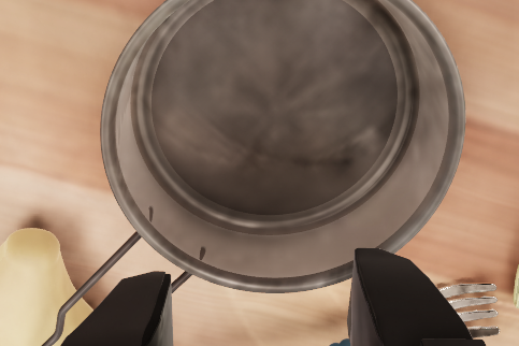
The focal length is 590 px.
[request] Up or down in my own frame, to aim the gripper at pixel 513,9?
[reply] Up
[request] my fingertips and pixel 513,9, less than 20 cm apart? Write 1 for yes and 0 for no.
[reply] 1
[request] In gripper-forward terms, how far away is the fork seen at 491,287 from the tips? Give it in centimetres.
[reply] ~5.9 cm
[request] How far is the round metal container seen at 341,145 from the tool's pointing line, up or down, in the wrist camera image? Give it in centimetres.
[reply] Up 1.5 cm
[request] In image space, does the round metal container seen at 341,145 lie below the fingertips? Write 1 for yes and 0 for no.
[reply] 0
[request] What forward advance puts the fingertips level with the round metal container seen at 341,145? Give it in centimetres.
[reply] ~5.6 cm
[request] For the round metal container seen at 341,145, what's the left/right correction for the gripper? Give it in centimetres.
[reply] Right 2.7 cm
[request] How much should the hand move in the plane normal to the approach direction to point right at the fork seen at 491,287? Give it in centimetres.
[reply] Right 8.6 cm and down 4.2 cm
